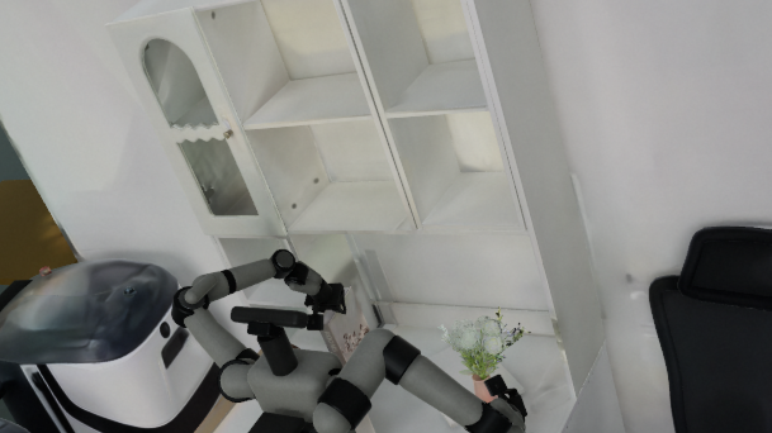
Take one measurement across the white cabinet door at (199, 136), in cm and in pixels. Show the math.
Actual size: about 64.4 cm
Endpoints: (148, 15), (242, 235)
Apparent size = sqrt((242 - 148)^2 + (235 - 15)^2) = 239 px
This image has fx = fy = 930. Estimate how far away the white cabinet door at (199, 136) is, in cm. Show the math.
Distance from the camera = focal length * actual size / apparent size = 930 * 64.4 / 239 = 250.6 cm
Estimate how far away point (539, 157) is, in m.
2.092
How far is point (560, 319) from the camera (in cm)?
223.9
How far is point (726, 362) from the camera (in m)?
2.216
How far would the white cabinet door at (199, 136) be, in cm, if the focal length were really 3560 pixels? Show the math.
Distance from the camera = focal length * actual size / apparent size = 3560 * 64.4 / 239 = 959.3 cm
